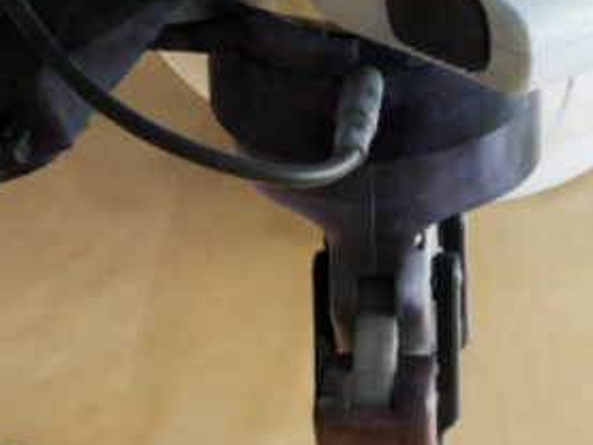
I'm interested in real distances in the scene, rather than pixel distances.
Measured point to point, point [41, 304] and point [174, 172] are 90 mm apart.
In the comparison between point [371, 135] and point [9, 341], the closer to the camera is point [371, 135].
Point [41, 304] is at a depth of 1084 mm.
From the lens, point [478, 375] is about 1037 mm away.
